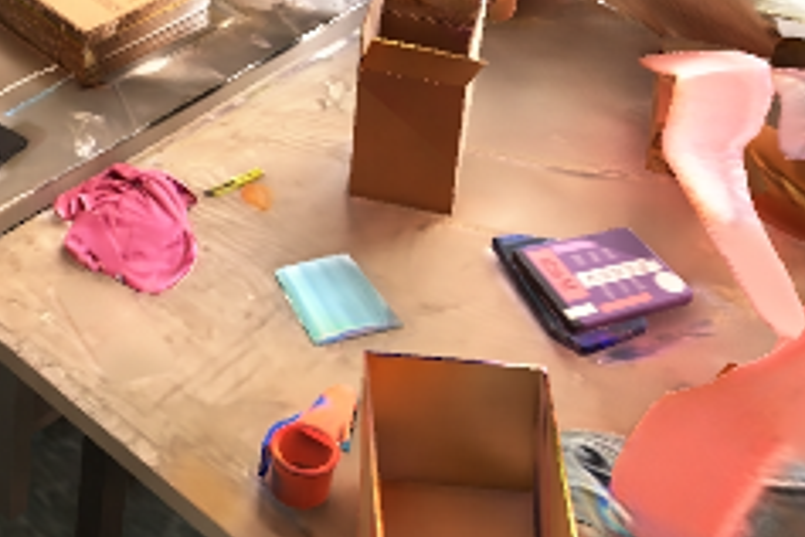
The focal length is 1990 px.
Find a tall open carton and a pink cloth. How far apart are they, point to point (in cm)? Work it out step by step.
Tall open carton: pixel (426, 90), depth ≈ 268.0 cm
Pink cloth: pixel (120, 243), depth ≈ 267.6 cm
Difference in the image plane ≈ 46.1 cm
Depth difference = 268.0 − 267.6 = 0.4 cm
Straight-line distance = √(difference in the image plane² + depth difference²) = √(46.1² + 0.4²) = 46.1 cm
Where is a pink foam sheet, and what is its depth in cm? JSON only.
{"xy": [796, 457], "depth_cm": 234.9}
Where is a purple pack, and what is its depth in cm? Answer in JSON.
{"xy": [630, 280], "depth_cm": 267.2}
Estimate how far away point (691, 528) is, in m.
2.318
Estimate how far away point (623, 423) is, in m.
2.504
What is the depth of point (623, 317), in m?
2.622
